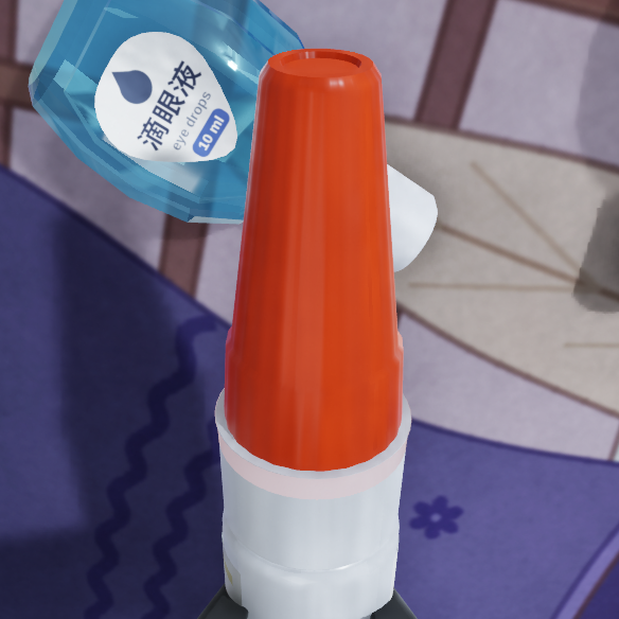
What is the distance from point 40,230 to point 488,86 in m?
0.069

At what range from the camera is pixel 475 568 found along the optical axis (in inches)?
5.92

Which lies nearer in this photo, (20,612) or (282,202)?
(282,202)

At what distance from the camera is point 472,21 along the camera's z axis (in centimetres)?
11.0

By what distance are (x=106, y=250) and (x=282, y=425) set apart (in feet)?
0.198

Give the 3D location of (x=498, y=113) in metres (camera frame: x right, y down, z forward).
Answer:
(0.027, -0.028, 0.115)

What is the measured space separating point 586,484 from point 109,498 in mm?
85

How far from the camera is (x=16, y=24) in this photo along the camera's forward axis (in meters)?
0.111

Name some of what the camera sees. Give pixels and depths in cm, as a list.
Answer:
- glue bottle [346,547]: 8.3 cm
- blue eye drop bottle [170,129]: 9.8 cm

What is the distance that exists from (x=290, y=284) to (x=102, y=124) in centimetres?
4.1

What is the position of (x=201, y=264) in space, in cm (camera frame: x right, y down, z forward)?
(-1.7, -0.7, 12.5)

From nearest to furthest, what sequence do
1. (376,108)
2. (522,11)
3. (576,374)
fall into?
(376,108) < (522,11) < (576,374)

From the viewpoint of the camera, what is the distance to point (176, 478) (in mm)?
143

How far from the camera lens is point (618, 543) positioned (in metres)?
0.147

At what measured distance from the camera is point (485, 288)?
0.126 m

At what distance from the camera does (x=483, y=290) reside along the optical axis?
12.7 cm

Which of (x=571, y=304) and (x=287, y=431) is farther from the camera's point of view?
(x=571, y=304)

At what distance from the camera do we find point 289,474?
7.7 cm
